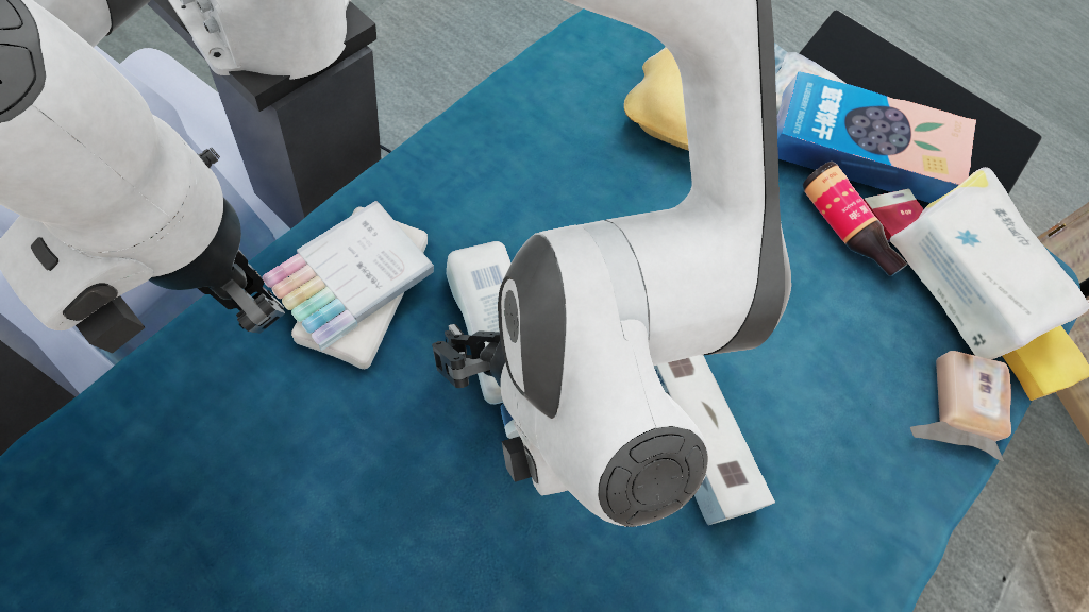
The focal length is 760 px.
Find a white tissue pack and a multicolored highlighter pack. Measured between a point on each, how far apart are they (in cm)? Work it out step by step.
White tissue pack: pixel (989, 248), depth ≈ 80.4 cm
Multicolored highlighter pack: pixel (362, 275), depth ≈ 73.7 cm
Difference across the image ≈ 65.1 cm
Depth difference = 80.4 − 73.7 = 6.7 cm
Total distance = √(difference across the image² + depth difference²) = √(65.1² + 6.7²) = 65.4 cm
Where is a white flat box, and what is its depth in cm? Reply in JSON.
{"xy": [364, 346], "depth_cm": 72.4}
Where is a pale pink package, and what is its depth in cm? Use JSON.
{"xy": [965, 420], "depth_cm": 77.4}
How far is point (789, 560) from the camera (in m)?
0.719
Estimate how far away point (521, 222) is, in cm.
83.2
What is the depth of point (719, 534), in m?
0.719
